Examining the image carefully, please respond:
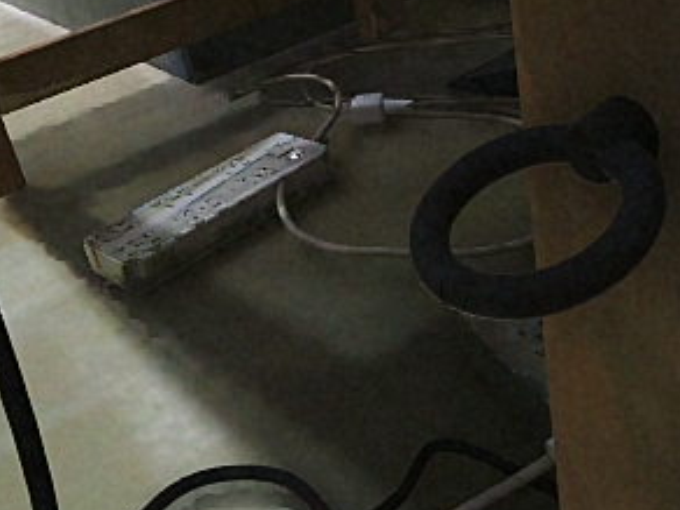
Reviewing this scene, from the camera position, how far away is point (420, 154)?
794 millimetres

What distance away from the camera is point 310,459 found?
0.507 metres

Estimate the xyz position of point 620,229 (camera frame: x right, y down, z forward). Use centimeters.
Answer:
(4.2, -0.4, 14.0)

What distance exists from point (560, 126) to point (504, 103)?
0.682 m

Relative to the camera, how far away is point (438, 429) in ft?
1.669

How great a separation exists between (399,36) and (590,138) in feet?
2.996

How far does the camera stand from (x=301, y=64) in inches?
41.11

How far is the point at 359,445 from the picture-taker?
1.670 feet

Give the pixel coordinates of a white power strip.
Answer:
(138,236)

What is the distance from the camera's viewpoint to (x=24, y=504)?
1.700ft

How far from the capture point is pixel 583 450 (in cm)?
22.0

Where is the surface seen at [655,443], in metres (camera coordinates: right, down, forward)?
(0.065, 0.039, 0.197)

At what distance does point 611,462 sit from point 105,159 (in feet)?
2.527

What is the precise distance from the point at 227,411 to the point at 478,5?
0.714 m

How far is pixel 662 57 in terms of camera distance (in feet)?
0.490
